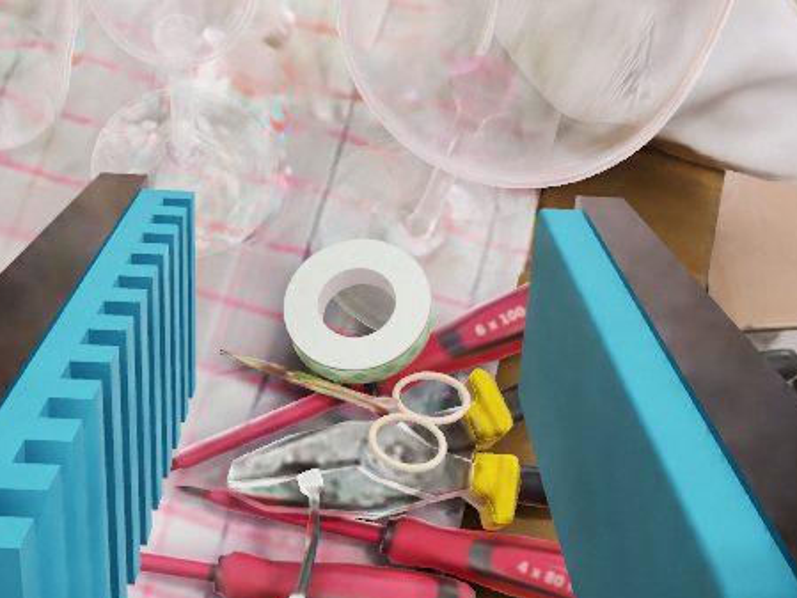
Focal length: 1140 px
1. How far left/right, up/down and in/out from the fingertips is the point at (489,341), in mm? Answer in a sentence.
Along the gripper's own axes, the point at (489,341) is offset from the fingertips by 43 millimetres to the right, 125 millimetres down and 276 millimetres forward.
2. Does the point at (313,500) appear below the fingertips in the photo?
Yes.
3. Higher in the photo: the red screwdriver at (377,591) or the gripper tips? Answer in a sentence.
The gripper tips are higher in the photo.
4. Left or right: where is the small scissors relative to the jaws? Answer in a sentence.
Horizontally, the small scissors are offset from the gripper to the left.
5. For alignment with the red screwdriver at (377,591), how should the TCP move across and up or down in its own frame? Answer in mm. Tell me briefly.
It's 5 millimetres to the right and 186 millimetres down.
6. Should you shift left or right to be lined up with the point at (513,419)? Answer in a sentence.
Relative to the end effector, the point at (513,419) falls on the right.
